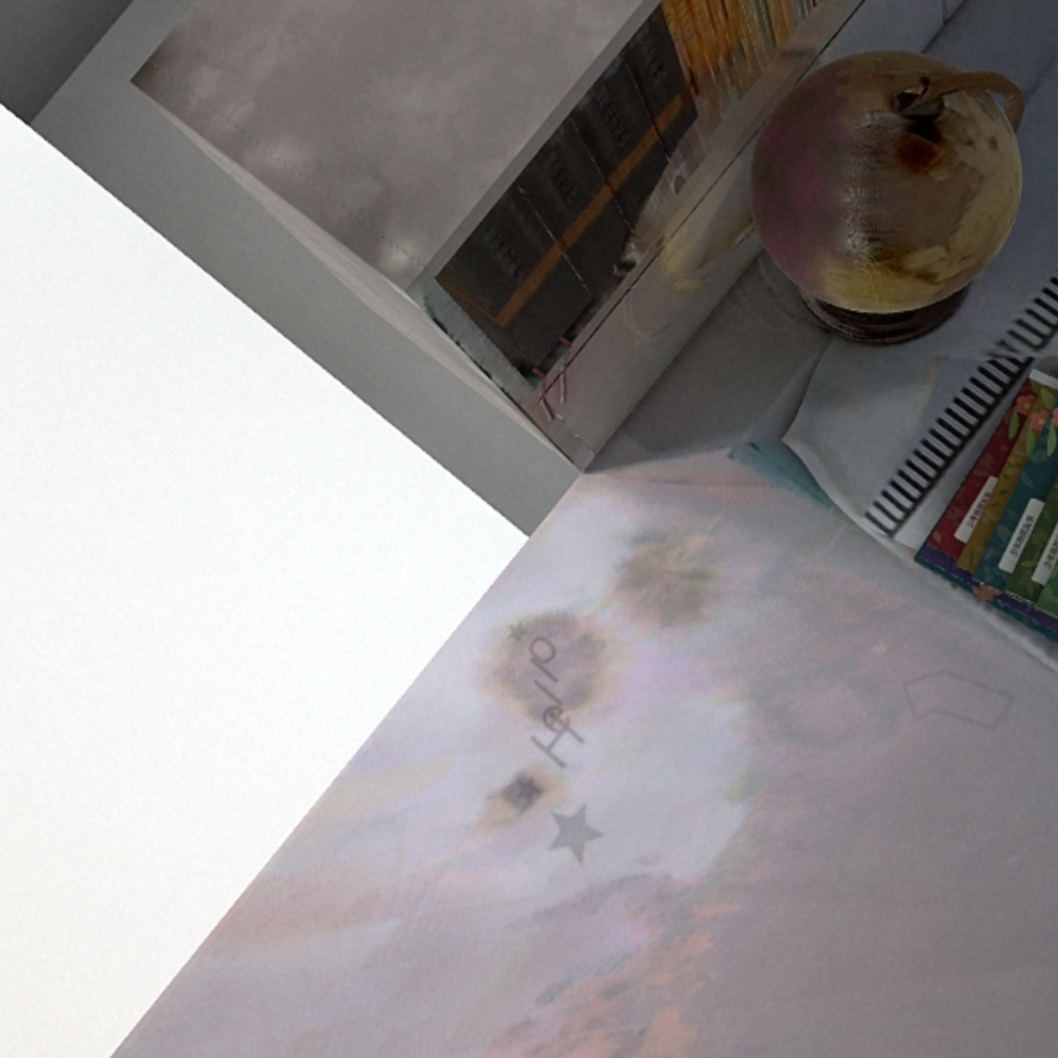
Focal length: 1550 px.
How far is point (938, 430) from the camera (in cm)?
125.6
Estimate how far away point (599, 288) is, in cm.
116.9
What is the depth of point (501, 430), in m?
2.162
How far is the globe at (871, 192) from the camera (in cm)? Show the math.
True span ≈ 18.9 cm
Opposite edges: (751, 161), (1011, 228)
Apparent span = √((1011 − 751)² + (228 − 161)²) = 268 px
Depth = focal length × true span / apparent span = 1550 × 18.9 / 268 = 109.3 cm
